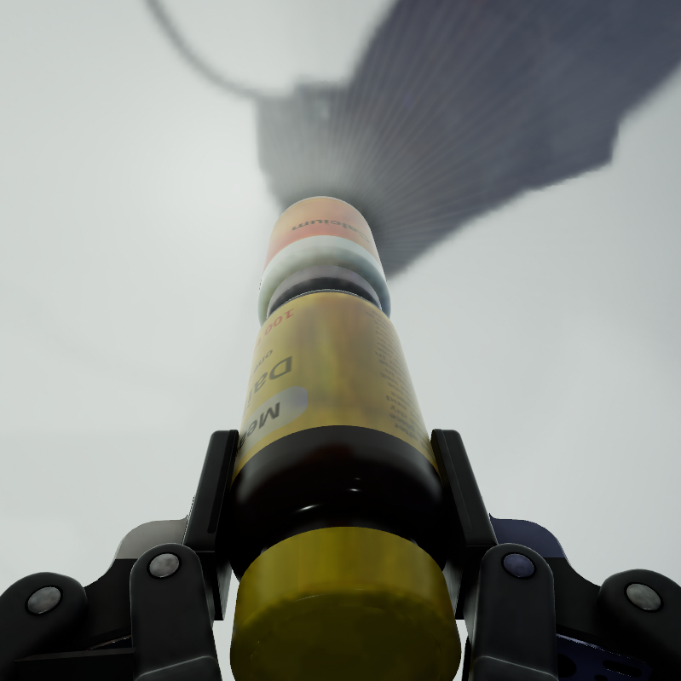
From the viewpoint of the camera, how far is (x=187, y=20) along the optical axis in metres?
0.24

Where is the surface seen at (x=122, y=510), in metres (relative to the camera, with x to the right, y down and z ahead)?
(-0.140, 0.109, 0.362)

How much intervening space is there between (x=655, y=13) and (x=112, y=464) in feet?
1.17

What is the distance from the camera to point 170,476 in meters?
0.35

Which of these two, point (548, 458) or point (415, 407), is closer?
point (415, 407)

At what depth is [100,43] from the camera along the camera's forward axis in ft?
0.80

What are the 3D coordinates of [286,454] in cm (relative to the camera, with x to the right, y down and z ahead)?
(-1.0, 2.2, 11.1)

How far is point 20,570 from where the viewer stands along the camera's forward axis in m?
0.38

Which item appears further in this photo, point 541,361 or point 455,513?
point 541,361

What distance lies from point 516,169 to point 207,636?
249mm

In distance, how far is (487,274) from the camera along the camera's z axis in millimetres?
299

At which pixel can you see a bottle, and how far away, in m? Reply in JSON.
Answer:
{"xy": [298, 235], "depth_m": 0.223}

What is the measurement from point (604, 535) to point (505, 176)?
0.26 meters

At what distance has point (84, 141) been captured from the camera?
26.0cm

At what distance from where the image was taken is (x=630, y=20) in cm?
24.9

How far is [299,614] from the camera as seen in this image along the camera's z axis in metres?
0.09

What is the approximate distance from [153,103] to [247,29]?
5.2cm

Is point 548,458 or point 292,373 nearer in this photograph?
point 292,373
